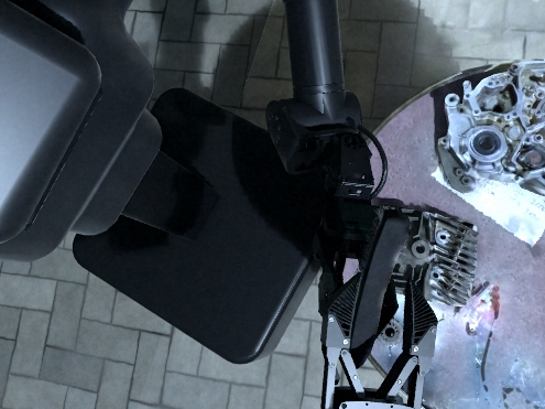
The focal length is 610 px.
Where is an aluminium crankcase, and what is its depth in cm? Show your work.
Location: (523, 109)
Edge pixels: (534, 192), (543, 60)
Apparent size = √((543 - 534)² + (192 - 60)²) = 132 px
Physical size ≈ 19.8 cm
Distance from the camera = focal length × physical size / apparent size = 610 × 19.8 / 132 = 91.5 cm
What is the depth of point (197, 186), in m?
1.461
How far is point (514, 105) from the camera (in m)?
0.920
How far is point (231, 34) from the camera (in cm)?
206.0
